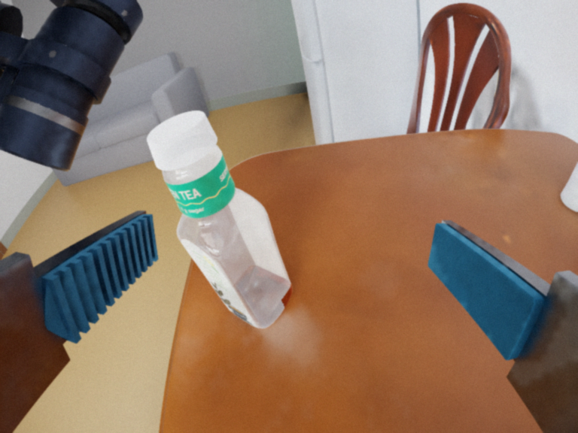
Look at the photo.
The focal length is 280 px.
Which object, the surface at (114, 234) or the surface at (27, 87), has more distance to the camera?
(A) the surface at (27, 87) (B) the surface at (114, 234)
(A)

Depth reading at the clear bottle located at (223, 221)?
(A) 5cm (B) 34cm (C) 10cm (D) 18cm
(D)

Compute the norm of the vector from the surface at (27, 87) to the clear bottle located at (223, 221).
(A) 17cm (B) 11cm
(A)

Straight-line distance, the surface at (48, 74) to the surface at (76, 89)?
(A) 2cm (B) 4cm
(A)

